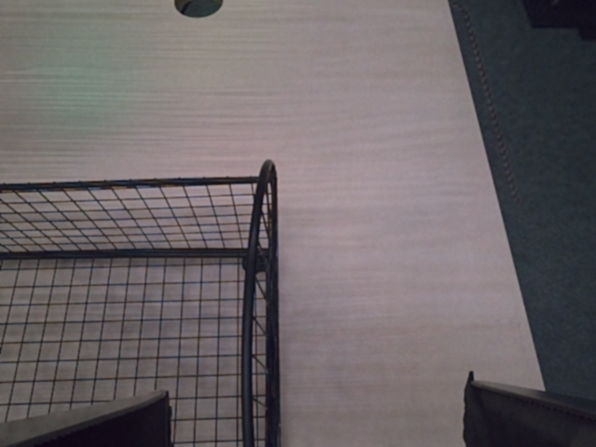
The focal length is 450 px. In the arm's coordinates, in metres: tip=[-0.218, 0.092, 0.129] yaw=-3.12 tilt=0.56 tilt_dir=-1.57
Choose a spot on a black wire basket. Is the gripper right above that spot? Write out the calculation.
Black wire basket: at (255, 257)
Going straight down, the gripper lands at: (299, 433)
Gap right in the picture: about -0.018 m
Gap up in the picture: about 0.052 m
Picture right, in the arm's axes = (cos(yaw), sin(yaw)) = (cos(-3.12), sin(-3.12)) = (-1.000, -0.022)
Picture up, in the arm's axes = (-sin(yaw), cos(yaw)) = (0.022, -1.000)
Move = gap right * picture right + gap up * picture up = -0.018 * (-1.000, -0.022) + 0.052 * (0.022, -1.000) = (0.019, -0.052) m
Target = tip + move = (-0.218, 0.092) + (0.019, -0.052) = (-0.199, 0.040) m
Length of the move = sqrt(0.019^2 + (-0.052)^2) = 0.055 m
Lined up (within 0.02 m)? 0.055 >= 0.02, so no
